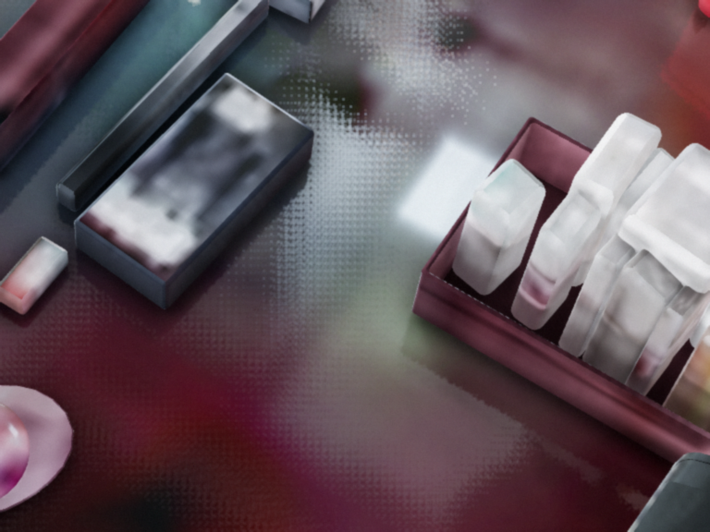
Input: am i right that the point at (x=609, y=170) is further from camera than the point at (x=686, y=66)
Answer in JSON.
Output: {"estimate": false}
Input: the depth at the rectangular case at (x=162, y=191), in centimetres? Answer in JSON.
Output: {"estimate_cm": 75.9}
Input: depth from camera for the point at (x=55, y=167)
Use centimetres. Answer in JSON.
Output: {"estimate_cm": 78.6}
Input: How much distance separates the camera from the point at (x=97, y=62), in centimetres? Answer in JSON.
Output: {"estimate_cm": 81.7}
